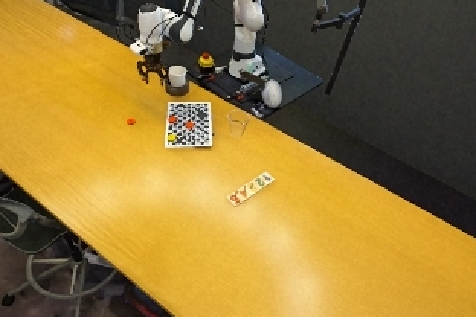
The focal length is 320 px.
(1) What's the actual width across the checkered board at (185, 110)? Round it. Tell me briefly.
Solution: The checkered board at (185, 110) is roughly 0.2 m across.
